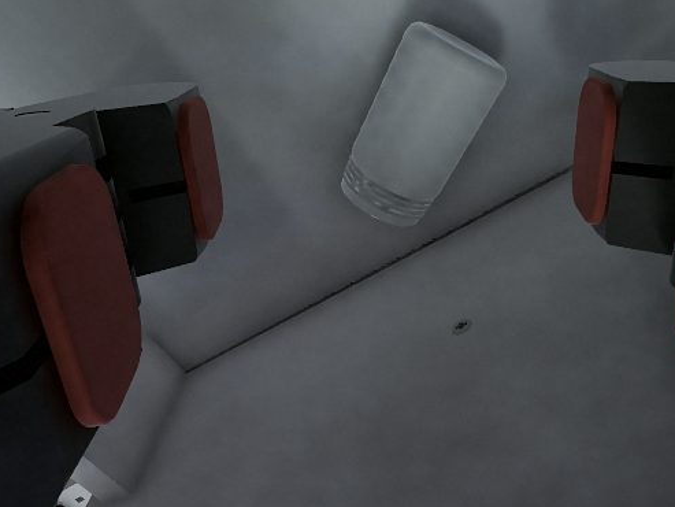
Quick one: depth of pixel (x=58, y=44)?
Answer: 9.4 in.
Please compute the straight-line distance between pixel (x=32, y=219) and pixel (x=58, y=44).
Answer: 8.0 in.
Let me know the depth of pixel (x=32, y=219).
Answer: 2.7 in.
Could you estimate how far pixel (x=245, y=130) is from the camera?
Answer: 9.8 in.
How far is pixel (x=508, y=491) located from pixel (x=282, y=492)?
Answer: 3.2 in.
